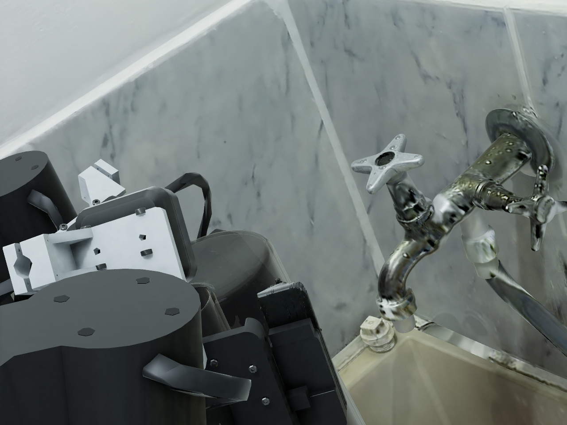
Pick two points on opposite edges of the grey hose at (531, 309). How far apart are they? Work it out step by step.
Physical span ≈ 1.6 cm
Edge pixels: (523, 317), (539, 302)
Apparent span = √((539 - 523)² + (317 - 302)²) = 22 px
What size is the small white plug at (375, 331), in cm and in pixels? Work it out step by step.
Physical span ≈ 3.5 cm
Edge pixels: (364, 321), (392, 347)
Apparent span = √((392 - 364)² + (347 - 321)²) = 38 px
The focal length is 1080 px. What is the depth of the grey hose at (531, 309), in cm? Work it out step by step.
Distance from the camera = focal length · physical span / apparent span = 1080 · 1.6 / 22 = 78.5 cm
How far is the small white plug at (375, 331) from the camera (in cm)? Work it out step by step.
Distance from the camera = focal length · physical span / apparent span = 1080 · 3.5 / 38 = 99.5 cm
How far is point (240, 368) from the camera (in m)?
0.446
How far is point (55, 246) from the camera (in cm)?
42.3
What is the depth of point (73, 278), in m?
0.365
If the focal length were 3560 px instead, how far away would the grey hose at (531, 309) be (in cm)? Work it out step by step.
Distance from the camera = focal length · physical span / apparent span = 3560 · 1.6 / 22 = 258.9 cm
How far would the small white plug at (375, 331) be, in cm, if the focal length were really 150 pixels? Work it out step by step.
Distance from the camera = focal length · physical span / apparent span = 150 · 3.5 / 38 = 13.8 cm
